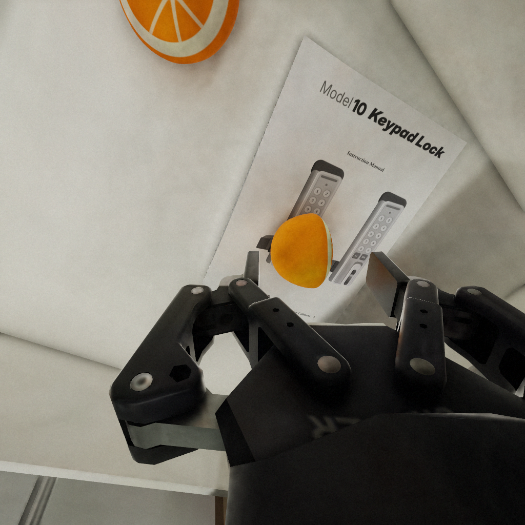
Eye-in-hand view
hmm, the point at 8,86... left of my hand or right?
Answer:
left
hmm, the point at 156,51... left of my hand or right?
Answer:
left
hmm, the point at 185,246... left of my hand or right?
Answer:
left
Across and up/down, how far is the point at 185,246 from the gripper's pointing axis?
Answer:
left: 9.4 cm; down: 1.2 cm
